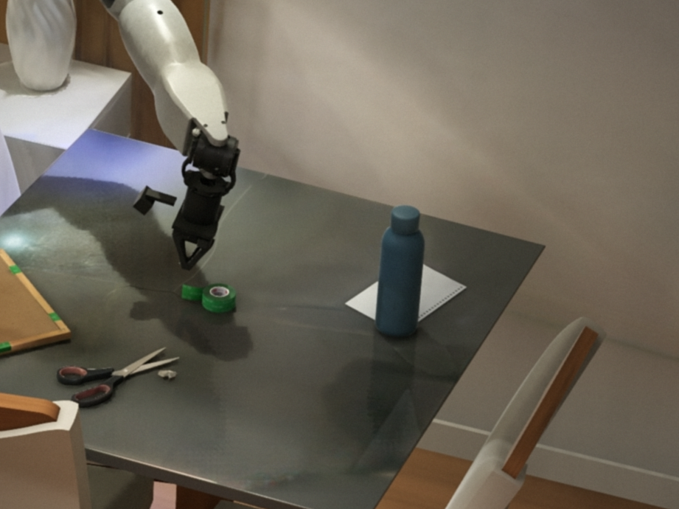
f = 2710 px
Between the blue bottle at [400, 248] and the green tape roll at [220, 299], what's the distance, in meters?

0.32 metres.

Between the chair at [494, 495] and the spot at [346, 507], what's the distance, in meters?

0.27 metres.

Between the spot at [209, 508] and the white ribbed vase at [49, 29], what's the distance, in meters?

1.01 metres.

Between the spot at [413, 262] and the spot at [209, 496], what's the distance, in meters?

0.58 metres.

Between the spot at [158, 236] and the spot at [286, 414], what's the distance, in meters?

0.55 metres.

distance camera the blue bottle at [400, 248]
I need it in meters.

4.25 metres.

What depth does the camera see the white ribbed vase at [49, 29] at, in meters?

5.00 metres.

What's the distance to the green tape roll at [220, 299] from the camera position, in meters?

4.36 metres.

